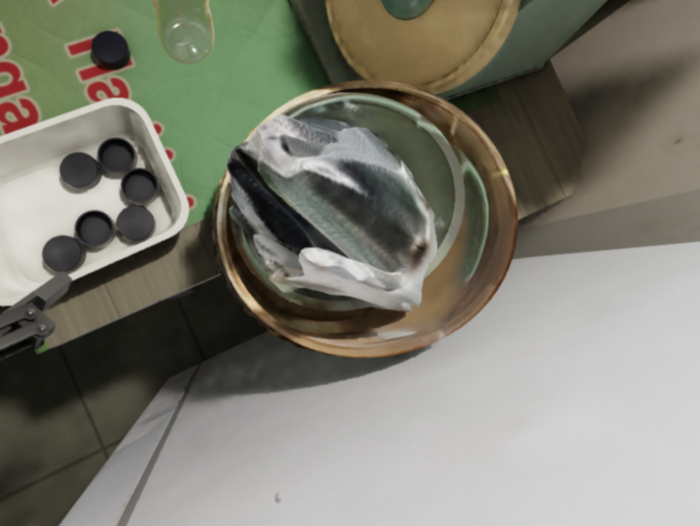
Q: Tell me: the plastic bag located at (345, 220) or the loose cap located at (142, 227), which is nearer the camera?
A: the plastic bag
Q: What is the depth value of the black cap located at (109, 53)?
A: 20.7 inches
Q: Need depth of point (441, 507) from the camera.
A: 9.3 inches
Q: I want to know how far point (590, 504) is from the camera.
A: 7.9 inches
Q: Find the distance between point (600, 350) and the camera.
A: 13.0 inches
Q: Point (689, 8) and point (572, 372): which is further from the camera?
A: point (689, 8)
